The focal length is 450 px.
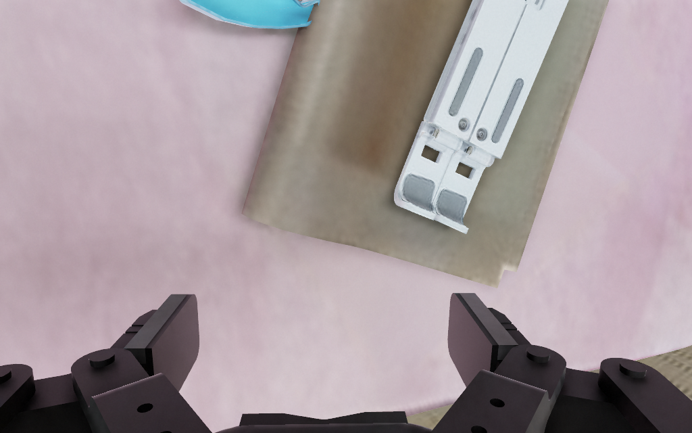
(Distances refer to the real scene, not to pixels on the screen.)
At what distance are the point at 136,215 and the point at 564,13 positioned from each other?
319 mm

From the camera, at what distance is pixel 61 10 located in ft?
0.75

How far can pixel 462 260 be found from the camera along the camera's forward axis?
0.34 m

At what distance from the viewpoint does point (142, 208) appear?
261 millimetres

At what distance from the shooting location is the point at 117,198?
0.26 m

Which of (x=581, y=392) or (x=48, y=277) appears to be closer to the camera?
(x=581, y=392)

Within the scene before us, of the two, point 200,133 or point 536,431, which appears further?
point 200,133

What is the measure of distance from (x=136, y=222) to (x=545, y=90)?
0.963 ft

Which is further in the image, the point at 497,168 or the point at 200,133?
the point at 497,168

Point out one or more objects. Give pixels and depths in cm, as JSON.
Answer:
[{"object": "white folded laptop stand", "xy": [477, 118], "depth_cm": 29.9}]

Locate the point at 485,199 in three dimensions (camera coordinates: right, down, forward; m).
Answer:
(0.103, -0.012, 0.334)

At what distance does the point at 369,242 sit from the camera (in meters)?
0.31

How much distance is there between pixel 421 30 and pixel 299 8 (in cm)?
8.2

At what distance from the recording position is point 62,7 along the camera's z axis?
0.750 feet

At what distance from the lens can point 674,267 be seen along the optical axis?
1.403 ft

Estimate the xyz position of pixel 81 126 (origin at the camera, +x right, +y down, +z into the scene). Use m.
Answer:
(-0.142, -0.048, 0.242)

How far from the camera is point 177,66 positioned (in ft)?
0.82

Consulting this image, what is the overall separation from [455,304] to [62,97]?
0.23 m
